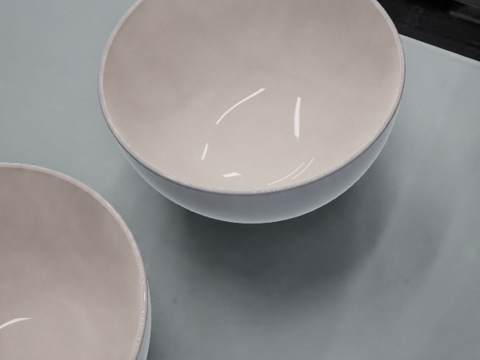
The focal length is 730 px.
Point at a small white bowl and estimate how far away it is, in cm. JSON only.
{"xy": [221, 140], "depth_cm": 33.1}
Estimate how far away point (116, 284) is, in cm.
27.7
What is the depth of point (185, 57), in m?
0.332
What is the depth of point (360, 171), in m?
0.275
